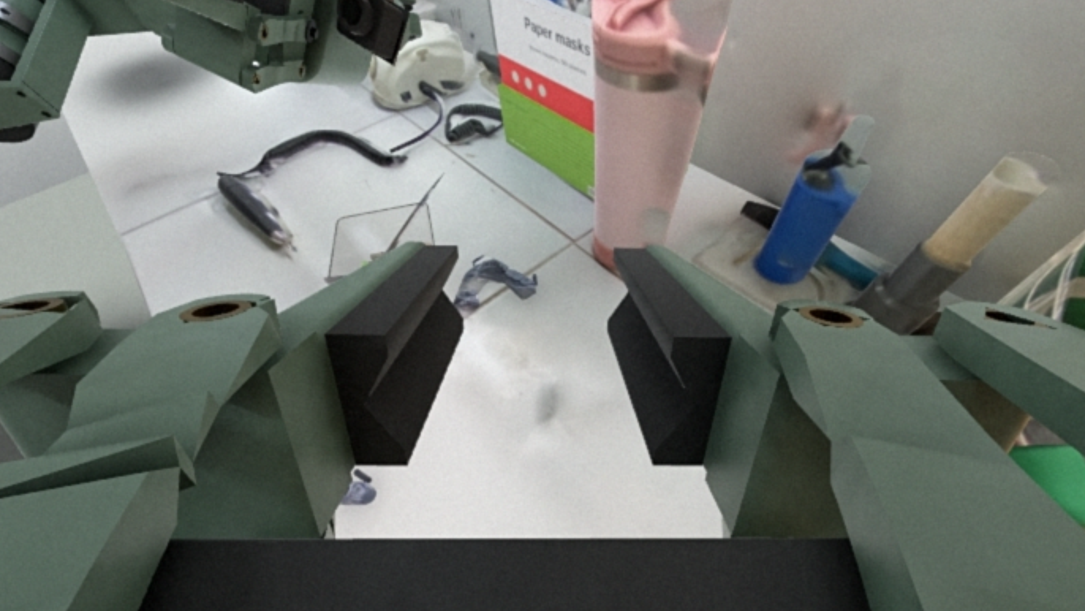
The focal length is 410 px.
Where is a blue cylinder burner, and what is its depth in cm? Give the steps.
Pixel: (839, 174)
Edge pixels: (794, 181), (846, 215)
Size in pixels = √((846 − 794)² + (215 − 181)²) = 62 px
Physical size ≈ 5.0 cm
Distance from the camera = focal length × physical size ÷ size in pixels = 410 × 5.0 ÷ 62 = 33.1 cm
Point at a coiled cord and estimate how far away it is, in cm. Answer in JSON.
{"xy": [475, 125], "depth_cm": 57.0}
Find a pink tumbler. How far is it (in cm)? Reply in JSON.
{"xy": [633, 98], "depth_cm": 29.1}
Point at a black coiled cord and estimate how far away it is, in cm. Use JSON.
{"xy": [294, 141], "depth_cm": 58.7}
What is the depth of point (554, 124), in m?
0.480
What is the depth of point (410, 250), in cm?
8.8
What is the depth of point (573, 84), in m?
0.429
